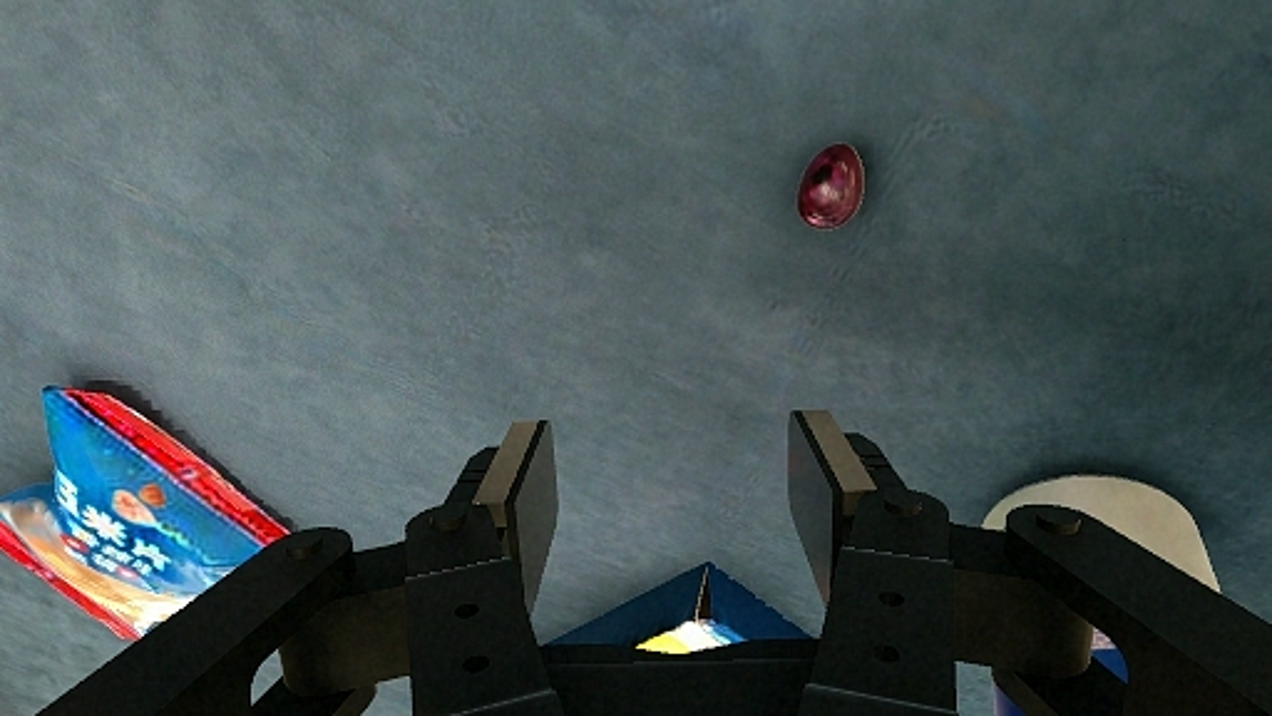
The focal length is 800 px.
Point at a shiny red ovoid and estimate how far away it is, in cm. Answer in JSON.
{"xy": [823, 185], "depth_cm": 20.3}
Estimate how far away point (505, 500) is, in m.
0.120
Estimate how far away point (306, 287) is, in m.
0.294
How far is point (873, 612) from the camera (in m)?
0.079
